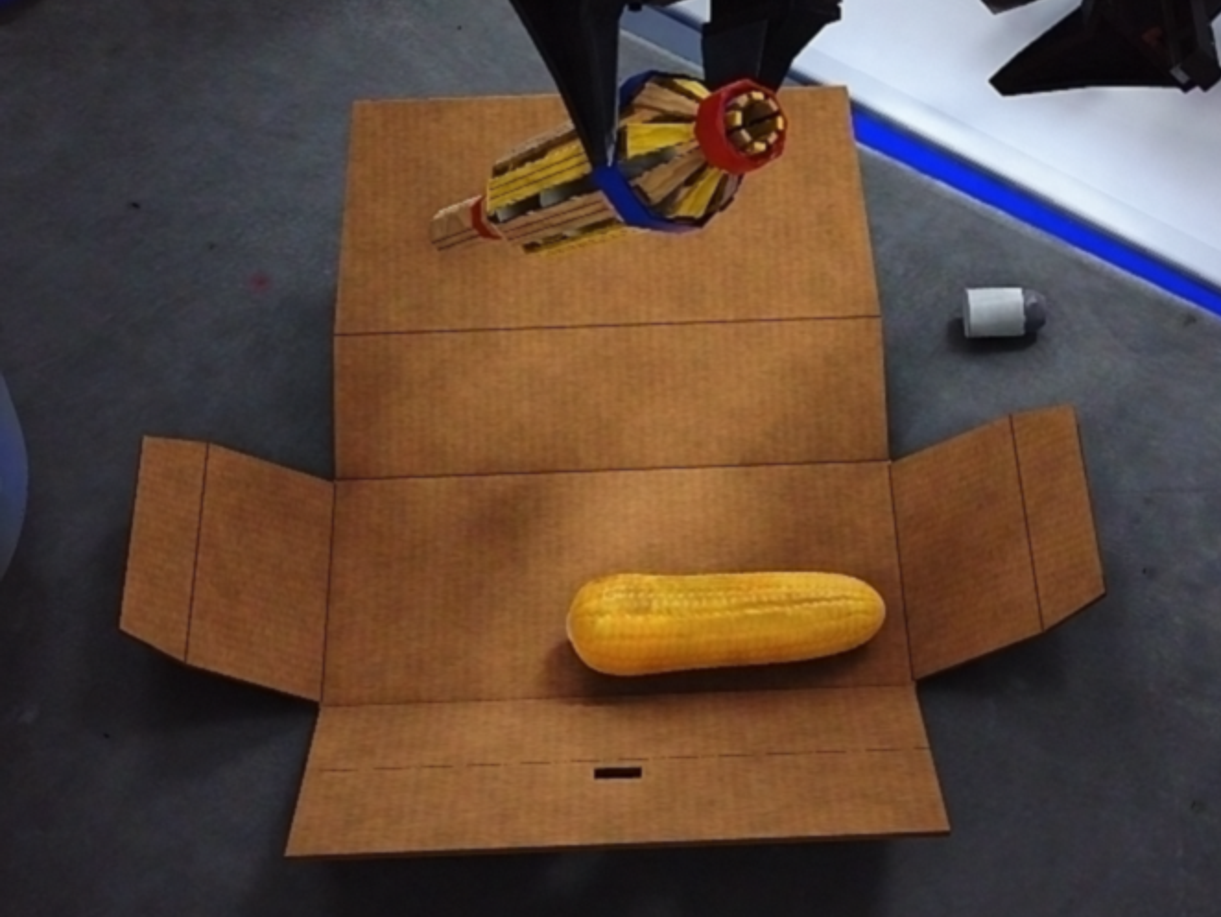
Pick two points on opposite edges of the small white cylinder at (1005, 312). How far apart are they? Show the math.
Actual size ≈ 3.9 cm
Endpoints: (962, 312), (1045, 312)
Size in pixels = 1045 − 962 = 83 px
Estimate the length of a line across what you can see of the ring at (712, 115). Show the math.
Actual size ≈ 3.3 cm
Endpoints: (721, 88), (761, 167)
Size in pixels = √((761 − 721)² + (167 − 88)²) = 89 px
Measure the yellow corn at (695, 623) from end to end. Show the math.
Actual size ≈ 13.3 cm
Endpoints: (566, 625), (883, 621)
Size in pixels = √((883 − 566)² + (625 − 621)²) = 317 px
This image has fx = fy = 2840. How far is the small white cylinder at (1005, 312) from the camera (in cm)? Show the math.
Distance = focal length × actual size ÷ size in pixels = 2840 × 3.9 ÷ 83 = 133.4 cm
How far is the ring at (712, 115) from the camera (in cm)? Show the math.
Distance = focal length × actual size ÷ size in pixels = 2840 × 3.3 ÷ 89 = 105.3 cm
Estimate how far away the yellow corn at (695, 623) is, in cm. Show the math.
Distance = focal length × actual size ÷ size in pixels = 2840 × 13.3 ÷ 317 = 119.2 cm
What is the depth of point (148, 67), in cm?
148.0
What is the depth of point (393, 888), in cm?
114.1
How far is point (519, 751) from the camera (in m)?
1.150
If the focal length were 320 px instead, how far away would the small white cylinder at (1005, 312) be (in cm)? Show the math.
Distance = focal length × actual size ÷ size in pixels = 320 × 3.9 ÷ 83 = 15.0 cm
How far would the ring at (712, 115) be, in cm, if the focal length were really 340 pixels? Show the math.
Distance = focal length × actual size ÷ size in pixels = 340 × 3.3 ÷ 89 = 12.6 cm
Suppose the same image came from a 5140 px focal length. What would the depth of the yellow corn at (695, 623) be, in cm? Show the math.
Distance = focal length × actual size ÷ size in pixels = 5140 × 13.3 ÷ 317 = 215.7 cm
